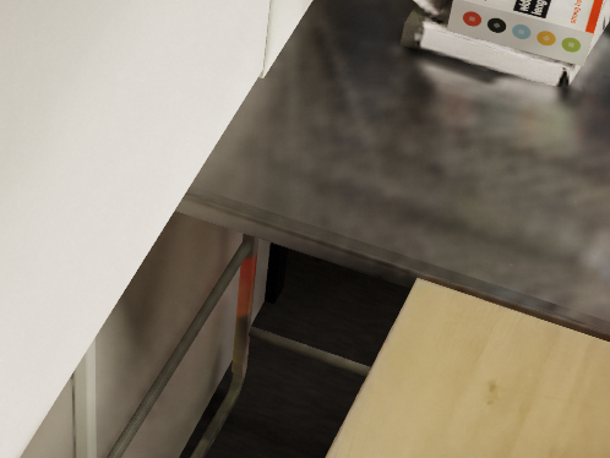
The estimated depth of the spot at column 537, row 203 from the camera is 169 centimetres.
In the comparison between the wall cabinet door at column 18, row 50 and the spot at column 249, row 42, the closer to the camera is the wall cabinet door at column 18, row 50.
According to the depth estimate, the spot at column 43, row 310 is 77 centimetres from the camera.
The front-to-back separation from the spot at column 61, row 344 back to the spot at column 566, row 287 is 79 centimetres.
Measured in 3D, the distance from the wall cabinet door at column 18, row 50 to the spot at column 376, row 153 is 110 centimetres.
